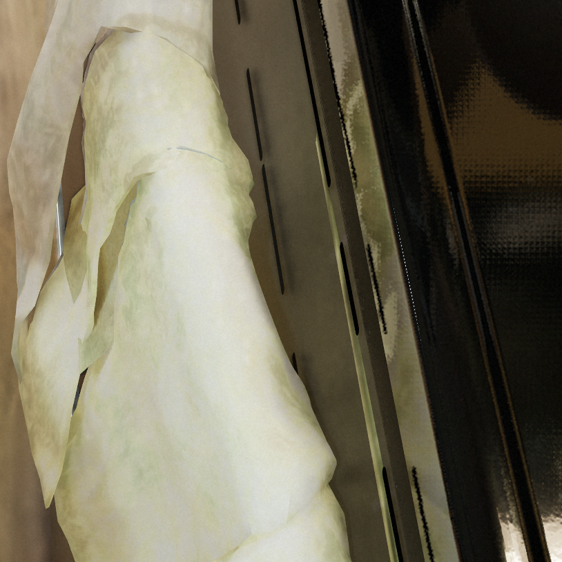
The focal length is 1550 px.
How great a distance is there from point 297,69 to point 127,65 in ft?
0.223

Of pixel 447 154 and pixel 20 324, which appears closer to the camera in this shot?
pixel 447 154

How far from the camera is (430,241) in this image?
1.680ft

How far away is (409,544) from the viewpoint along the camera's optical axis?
0.499m

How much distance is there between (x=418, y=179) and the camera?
1.723 ft

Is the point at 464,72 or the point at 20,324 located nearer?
the point at 464,72

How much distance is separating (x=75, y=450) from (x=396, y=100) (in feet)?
1.023

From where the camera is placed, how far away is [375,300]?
0.531 m

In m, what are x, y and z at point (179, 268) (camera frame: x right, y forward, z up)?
(-0.037, 0.569, 0.004)

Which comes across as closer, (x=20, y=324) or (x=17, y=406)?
(x=20, y=324)

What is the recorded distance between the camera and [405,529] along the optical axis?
0.501 metres

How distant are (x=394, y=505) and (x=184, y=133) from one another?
0.173m

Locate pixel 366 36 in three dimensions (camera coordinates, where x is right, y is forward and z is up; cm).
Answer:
(3.1, 55.6, 8.8)

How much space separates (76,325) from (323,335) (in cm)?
16.4

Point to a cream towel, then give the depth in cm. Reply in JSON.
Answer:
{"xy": [158, 495], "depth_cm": 63.6}

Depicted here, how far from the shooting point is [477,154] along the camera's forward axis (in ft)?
1.786

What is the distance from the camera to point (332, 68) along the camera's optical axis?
58.2 centimetres

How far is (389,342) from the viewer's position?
20.40 inches
